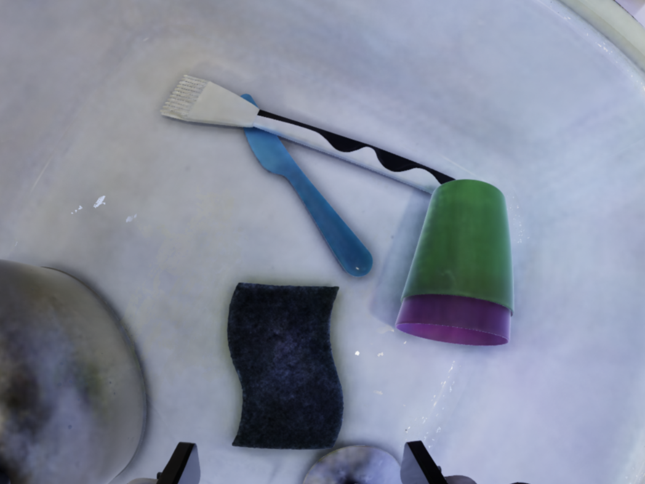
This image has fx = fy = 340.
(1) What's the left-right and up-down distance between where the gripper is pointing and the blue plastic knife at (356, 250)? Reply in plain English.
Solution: Needs 41 mm to the right and 87 mm up to point at the blue plastic knife at (356, 250).
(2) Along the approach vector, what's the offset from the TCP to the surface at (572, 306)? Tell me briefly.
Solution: 30 mm.
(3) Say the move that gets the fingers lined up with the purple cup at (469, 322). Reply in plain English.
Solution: 91 mm to the right and 51 mm up to line up with the purple cup at (469, 322).
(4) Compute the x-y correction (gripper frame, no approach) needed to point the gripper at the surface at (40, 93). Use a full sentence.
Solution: The gripper should go 217 mm to the left and 212 mm up.
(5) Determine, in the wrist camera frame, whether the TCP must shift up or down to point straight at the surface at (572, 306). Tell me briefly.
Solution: Shift up.
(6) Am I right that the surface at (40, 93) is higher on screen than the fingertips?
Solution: Yes.
